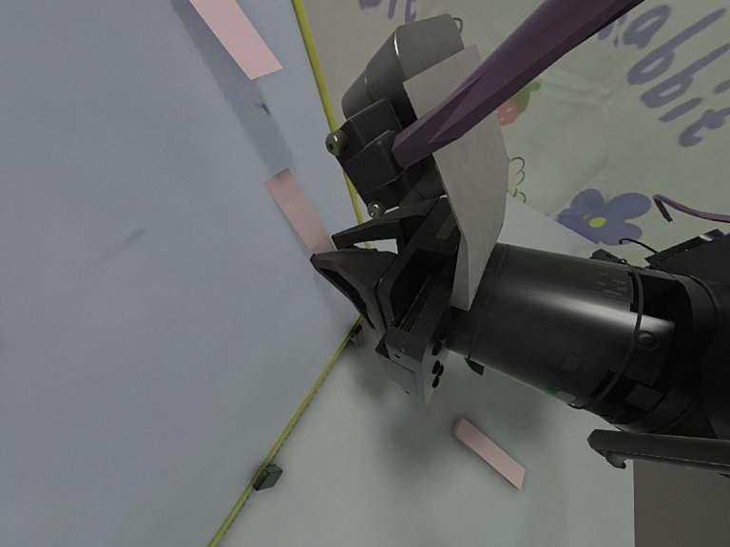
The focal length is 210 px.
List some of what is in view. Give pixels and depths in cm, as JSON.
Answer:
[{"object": "black whiteboard stand", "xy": [266, 476], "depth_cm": 17.4}, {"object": "pink sticky note", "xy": [304, 213], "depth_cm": 14.3}]

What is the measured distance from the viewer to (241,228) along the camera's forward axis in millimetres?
119

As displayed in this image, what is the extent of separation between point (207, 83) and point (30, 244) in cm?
8.5

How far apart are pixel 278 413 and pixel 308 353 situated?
0.054 m

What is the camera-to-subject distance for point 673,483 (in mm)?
923

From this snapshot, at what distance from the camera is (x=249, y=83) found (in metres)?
0.104

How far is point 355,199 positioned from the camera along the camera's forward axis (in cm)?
19.2

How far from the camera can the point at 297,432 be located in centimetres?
21.5

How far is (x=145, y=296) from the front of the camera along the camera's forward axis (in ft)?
0.305

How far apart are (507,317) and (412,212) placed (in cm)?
6.6

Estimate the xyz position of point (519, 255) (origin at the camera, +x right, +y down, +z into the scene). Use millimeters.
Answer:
(60, -7, 83)

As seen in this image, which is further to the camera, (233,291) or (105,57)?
(233,291)

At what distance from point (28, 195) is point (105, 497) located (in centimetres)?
13.4

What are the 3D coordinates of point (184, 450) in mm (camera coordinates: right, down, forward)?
(-105, 104, 125)

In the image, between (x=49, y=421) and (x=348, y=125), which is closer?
(x=348, y=125)

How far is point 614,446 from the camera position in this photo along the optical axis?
0.199ft

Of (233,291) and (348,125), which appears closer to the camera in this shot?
(348,125)

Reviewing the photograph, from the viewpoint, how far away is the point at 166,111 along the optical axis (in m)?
0.084
